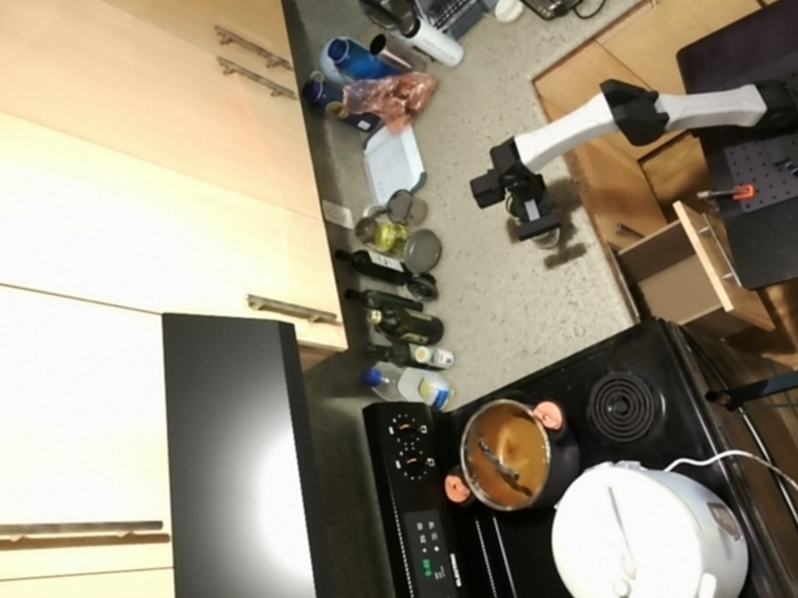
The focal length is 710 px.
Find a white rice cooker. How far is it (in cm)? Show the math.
Position in the image: (641, 581)
Endpoints: (552, 538), (747, 569)
Span in the image = sqrt((747 - 552)^2 + (569 - 538)^2) = 197 px
Actual span ≈ 32.8 cm
Distance = focal length * actual span / span in the image = 710 * 32.8 / 197 = 118.2 cm
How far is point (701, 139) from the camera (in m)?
1.590
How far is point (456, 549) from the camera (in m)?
1.533
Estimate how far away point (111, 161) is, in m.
1.186
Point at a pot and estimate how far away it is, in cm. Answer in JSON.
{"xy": [550, 421], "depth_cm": 144.0}
